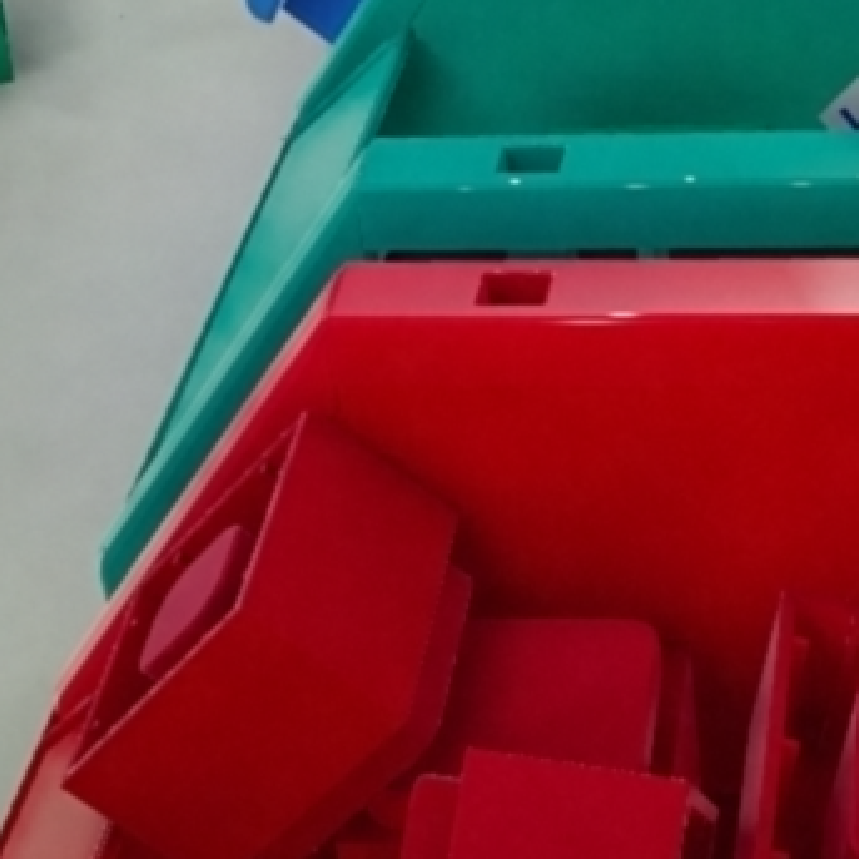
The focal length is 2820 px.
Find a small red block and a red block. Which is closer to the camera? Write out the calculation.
Small red block: pixel (509, 812), depth ≈ 23.1 cm
Red block: pixel (221, 767), depth ≈ 26.1 cm
Comparison: 23.1 < 26.1
Closer: small red block
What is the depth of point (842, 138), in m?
0.29
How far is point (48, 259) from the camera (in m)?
0.45
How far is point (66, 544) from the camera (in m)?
0.39
